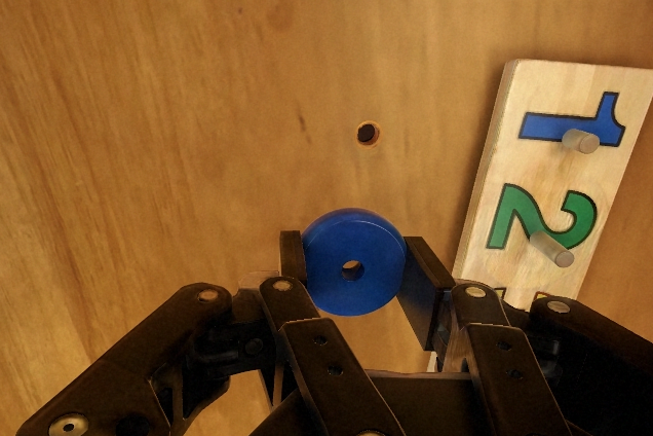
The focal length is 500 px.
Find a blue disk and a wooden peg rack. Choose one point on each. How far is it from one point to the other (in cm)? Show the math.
Blue disk: at (376, 252), depth: about 16.1 cm
Wooden peg rack: at (528, 170), depth: about 19.2 cm
Difference across the image: about 7.2 cm
Depth difference = 19.2 - 16.1 = 3.1 cm
Total distance = sqrt(difference across the image^2 + depth difference^2) = sqrt(7.2^2 + 3.1^2) = 7.8 cm
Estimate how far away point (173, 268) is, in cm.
22.1
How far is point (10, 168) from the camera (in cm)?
20.1
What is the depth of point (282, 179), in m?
0.205
